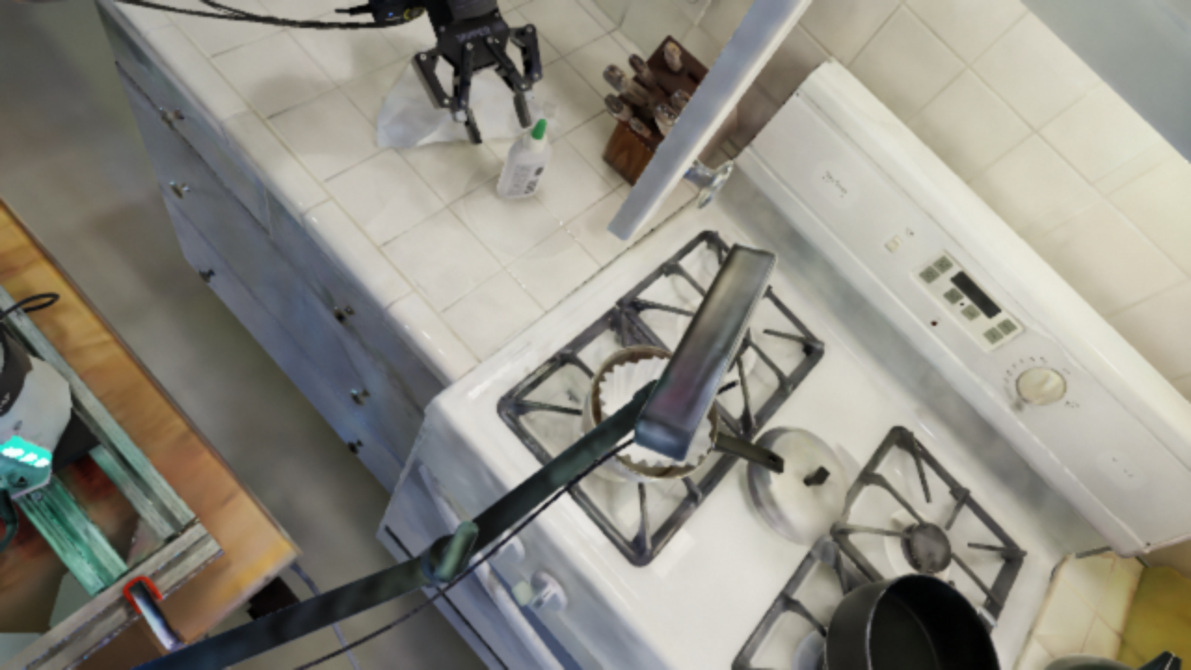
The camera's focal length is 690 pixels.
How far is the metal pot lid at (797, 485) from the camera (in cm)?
88.5
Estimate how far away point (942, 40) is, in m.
0.84
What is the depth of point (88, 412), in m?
0.75
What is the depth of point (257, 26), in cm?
92.3
